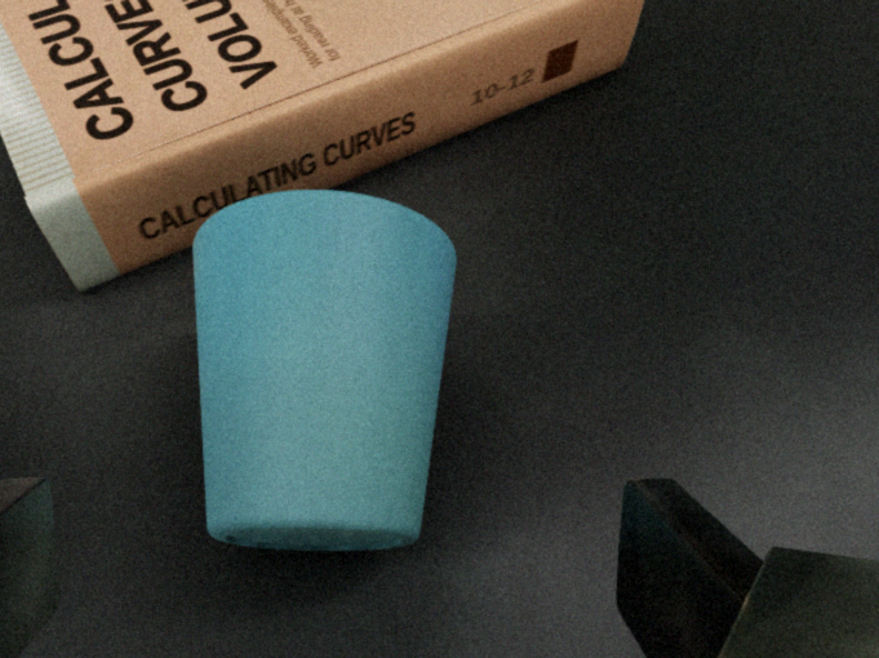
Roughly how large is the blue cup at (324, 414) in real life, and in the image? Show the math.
Physical size ≈ 9.6 cm
Edges: (324, 189), (324, 550)
Size in the image = 550 - 189 = 361 px
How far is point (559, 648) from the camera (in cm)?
20.5
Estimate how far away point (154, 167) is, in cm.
23.2
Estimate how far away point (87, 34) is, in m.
0.264
